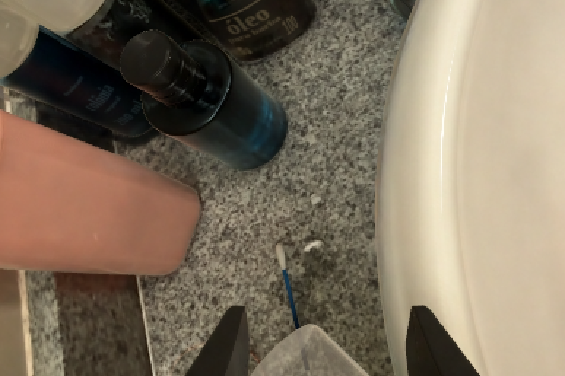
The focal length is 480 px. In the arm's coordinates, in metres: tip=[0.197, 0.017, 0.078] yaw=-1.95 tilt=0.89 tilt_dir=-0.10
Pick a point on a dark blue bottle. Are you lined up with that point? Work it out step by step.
Dark blue bottle: pixel (212, 108)
Going straight down, the gripper lands at: (418, 299)
Offset right in the picture ≈ -0.084 m
Offset up in the picture ≈ 0.089 m
Picture right, in the arm's axes = (cos(yaw), sin(yaw)) = (cos(-1.95), sin(-1.95)) = (-0.370, -0.929)
Picture up, in the arm's axes = (-sin(yaw), cos(yaw)) = (0.929, -0.370)
Move = offset right · picture right + offset up · picture up = -0.084 · (-0.370, -0.929) + 0.089 · (0.929, -0.370) = (0.114, 0.045) m
Target = tip + move = (0.197, 0.017) + (0.114, 0.045) = (0.311, 0.062) m
Distance to move = √(0.114² + 0.045²) = 0.123 m
Lined up (within 0.02 m)? 0.123 ≥ 0.02, so no
